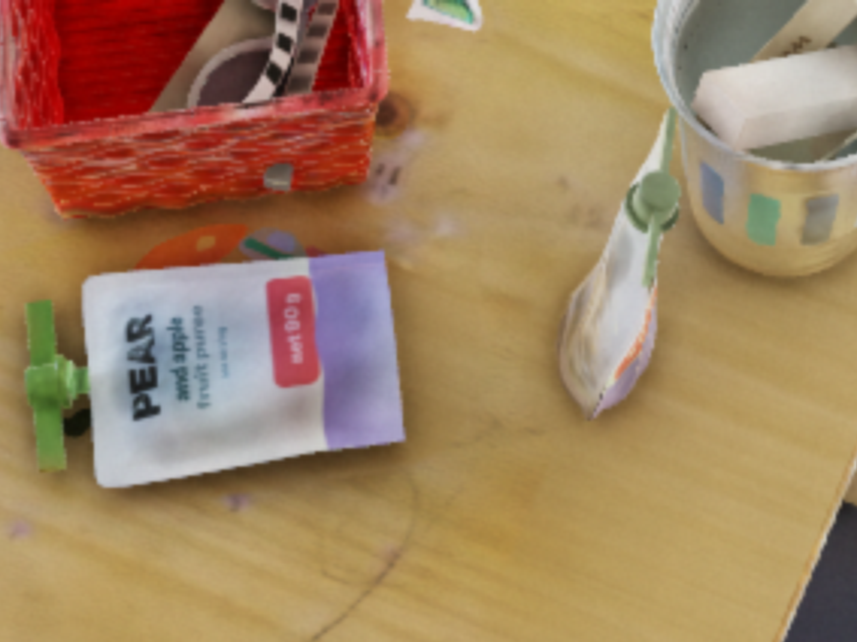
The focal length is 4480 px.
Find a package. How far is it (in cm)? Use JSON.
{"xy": [598, 380], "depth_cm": 154.0}
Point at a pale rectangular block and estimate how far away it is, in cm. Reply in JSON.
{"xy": [816, 80], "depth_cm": 148.5}
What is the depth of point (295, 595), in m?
1.55
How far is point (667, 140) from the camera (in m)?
1.47
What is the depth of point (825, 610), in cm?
210.4
